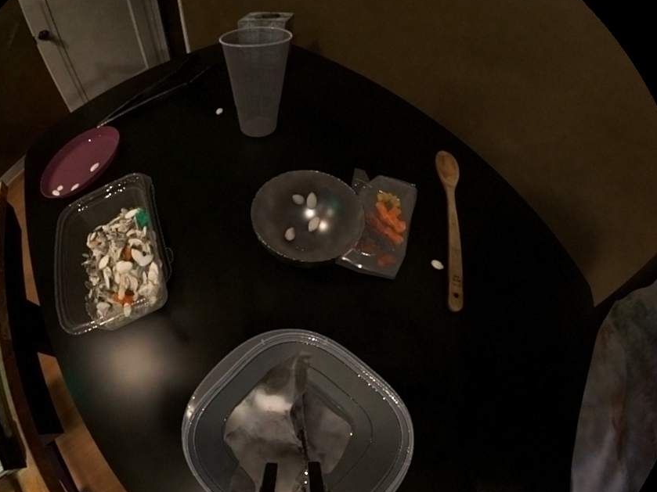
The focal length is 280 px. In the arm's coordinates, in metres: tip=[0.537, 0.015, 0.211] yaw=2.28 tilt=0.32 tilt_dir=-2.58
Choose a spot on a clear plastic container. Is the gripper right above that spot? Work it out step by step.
Clear plastic container: at (78, 321)
Spot straight below the gripper: (288, 441)
Error right in the picture ≈ -0.228 m
Error up in the picture ≈ 0.100 m
Picture right, in the arm's axes = (cos(yaw), sin(yaw)) = (cos(2.28), sin(2.28)) = (-0.651, 0.759)
Picture up, in the arm's axes = (-sin(yaw), cos(yaw)) = (-0.759, -0.651)
Move = error right × picture right + error up × picture up = -0.228 × (-0.651, 0.759) + 0.100 × (-0.759, -0.651) = (0.073, -0.238) m
Target = tip + move = (0.537, 0.015) + (0.073, -0.238) = (0.610, -0.223) m
Distance to move = √(0.073² + (-0.238)²) = 0.249 m
Lined up (within 0.02 m)? 0.249 ≥ 0.02, so no
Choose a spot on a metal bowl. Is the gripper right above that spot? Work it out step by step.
Metal bowl: at (271, 199)
Spot straight below the gripper: (288, 441)
Error right in the picture ≈ -0.021 m
Error up in the picture ≈ 0.262 m
Picture right, in the arm's axes = (cos(yaw), sin(yaw)) = (cos(2.28), sin(2.28)) = (-0.651, 0.759)
Picture up, in the arm's axes = (-sin(yaw), cos(yaw)) = (-0.759, -0.651)
Move = error right × picture right + error up × picture up = -0.021 × (-0.651, 0.759) + 0.262 × (-0.759, -0.651) = (-0.185, -0.187) m
Target = tip + move = (0.537, 0.015) + (-0.185, -0.187) = (0.352, -0.172) m
Distance to move = √((-0.185)² + (-0.187)²) = 0.263 m
Lined up (within 0.02 m)? 0.263 ≥ 0.02, so no
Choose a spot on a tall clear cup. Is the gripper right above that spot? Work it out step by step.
Tall clear cup: at (254, 66)
Spot straight below the gripper: (288, 441)
Error right in the picture ≈ -0.050 m
Error up in the picture ≈ 0.410 m
Picture right, in the arm's axes = (cos(yaw), sin(yaw)) = (cos(2.28), sin(2.28)) = (-0.651, 0.759)
Picture up, in the arm's axes = (-sin(yaw), cos(yaw)) = (-0.759, -0.651)
Move = error right × picture right + error up × picture up = -0.050 × (-0.651, 0.759) + 0.410 × (-0.759, -0.651) = (-0.279, -0.305) m
Target = tip + move = (0.537, 0.015) + (-0.279, -0.305) = (0.258, -0.290) m
Distance to move = √((-0.279)² + (-0.305)²) = 0.413 m
Lined up (within 0.02 m)? 0.413 ≥ 0.02, so no
